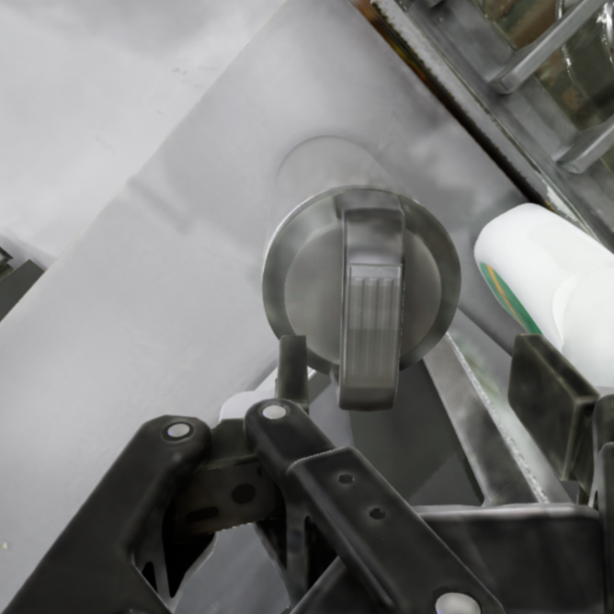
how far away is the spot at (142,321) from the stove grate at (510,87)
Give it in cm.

29.9 centimeters.

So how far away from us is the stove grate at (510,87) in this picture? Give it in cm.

31.1 centimeters.

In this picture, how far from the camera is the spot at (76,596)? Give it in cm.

8.0 centimeters.

